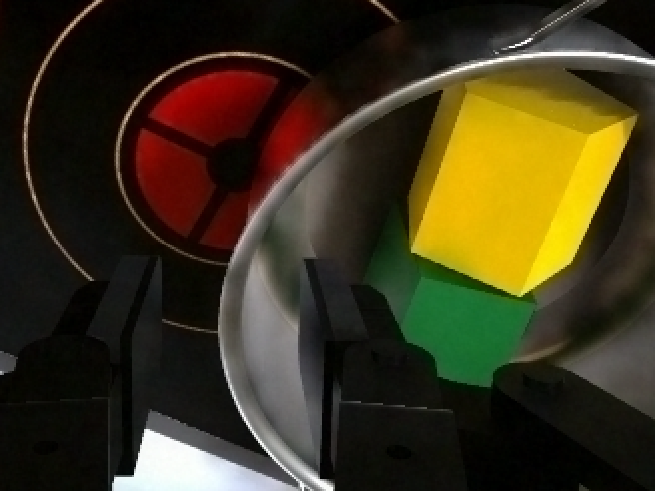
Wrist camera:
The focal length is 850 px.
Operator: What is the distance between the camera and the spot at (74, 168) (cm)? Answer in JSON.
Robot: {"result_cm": 21.0}
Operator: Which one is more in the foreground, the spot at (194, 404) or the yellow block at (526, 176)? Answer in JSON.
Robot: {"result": "yellow block at (526, 176)"}
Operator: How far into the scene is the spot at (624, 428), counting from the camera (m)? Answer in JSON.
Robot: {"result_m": 0.104}
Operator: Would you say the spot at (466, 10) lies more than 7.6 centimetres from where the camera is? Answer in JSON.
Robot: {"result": true}
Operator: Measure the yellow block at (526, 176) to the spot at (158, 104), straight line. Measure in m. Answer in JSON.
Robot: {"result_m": 0.087}
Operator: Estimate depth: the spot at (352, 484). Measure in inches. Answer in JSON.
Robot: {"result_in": 3.2}
